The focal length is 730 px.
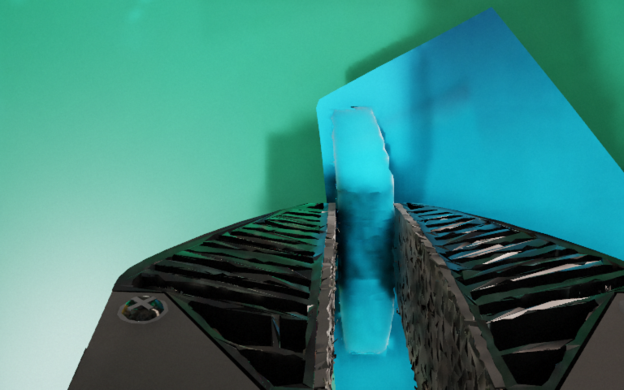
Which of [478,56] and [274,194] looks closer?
[478,56]

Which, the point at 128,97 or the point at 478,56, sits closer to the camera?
the point at 478,56

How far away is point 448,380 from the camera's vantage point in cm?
9.0

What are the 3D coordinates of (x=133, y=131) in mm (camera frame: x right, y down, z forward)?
(-46, -16, 188)

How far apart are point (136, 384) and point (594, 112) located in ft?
0.54

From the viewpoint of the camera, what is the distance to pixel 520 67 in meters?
0.14

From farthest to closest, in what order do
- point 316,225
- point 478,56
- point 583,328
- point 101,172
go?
1. point 101,172
2. point 478,56
3. point 316,225
4. point 583,328

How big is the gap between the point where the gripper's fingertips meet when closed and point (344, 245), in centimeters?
1.2

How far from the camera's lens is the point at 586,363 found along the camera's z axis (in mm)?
74

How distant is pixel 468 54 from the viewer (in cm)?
13.7

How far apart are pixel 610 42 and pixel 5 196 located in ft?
0.55

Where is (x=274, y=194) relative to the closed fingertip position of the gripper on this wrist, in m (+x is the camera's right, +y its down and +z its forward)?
(-0.019, -0.006, 0.054)

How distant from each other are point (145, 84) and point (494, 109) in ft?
0.31

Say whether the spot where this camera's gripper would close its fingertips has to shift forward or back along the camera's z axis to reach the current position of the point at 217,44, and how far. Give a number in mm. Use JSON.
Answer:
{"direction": "forward", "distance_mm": 53}

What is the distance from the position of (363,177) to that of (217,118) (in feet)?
0.25

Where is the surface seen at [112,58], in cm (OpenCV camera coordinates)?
(-5.1, -3.5, 18.8)

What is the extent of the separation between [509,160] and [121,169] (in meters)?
0.10

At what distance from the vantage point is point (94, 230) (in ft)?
0.61

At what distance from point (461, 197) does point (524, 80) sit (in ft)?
0.08

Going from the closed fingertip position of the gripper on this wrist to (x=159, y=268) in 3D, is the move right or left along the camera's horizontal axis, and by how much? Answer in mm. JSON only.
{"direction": "left", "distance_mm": 29}

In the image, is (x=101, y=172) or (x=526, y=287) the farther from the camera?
(x=101, y=172)

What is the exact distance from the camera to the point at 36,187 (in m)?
0.18

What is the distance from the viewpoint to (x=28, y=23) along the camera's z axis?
18.6 centimetres

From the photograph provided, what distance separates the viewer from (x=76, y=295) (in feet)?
0.61

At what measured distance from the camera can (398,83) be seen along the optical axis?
0.445ft

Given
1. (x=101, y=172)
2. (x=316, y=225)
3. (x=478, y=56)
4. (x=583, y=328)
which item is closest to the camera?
(x=583, y=328)

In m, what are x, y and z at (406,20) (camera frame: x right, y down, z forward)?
(0.025, -0.047, 0.196)
